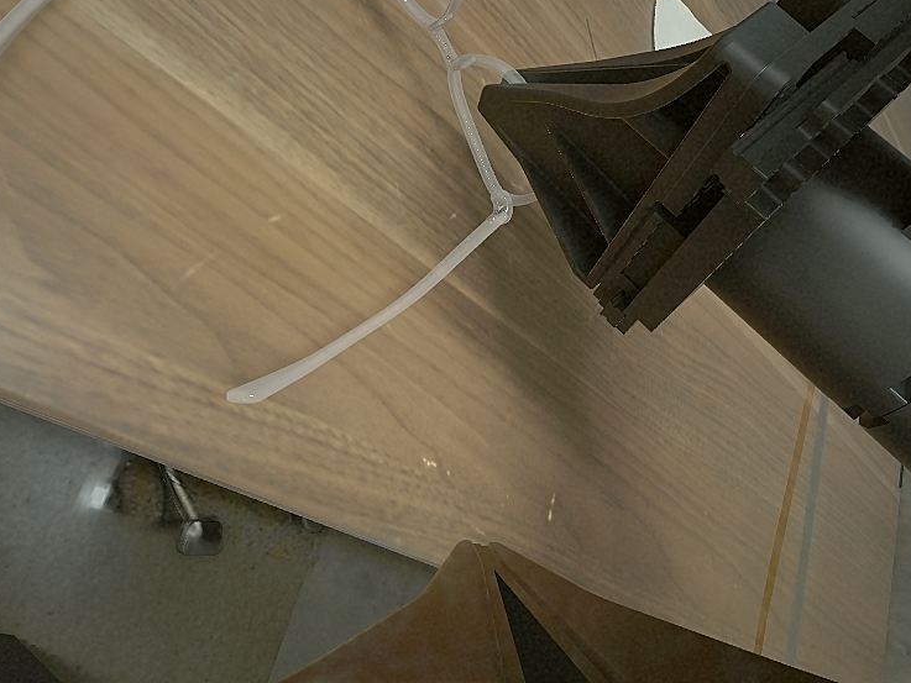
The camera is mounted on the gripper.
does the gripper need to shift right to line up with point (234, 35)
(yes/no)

No.

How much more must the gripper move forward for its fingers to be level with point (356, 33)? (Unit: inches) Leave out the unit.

9.2

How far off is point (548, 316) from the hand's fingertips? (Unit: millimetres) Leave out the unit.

268

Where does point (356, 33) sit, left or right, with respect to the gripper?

left

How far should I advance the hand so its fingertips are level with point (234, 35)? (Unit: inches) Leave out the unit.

7.7

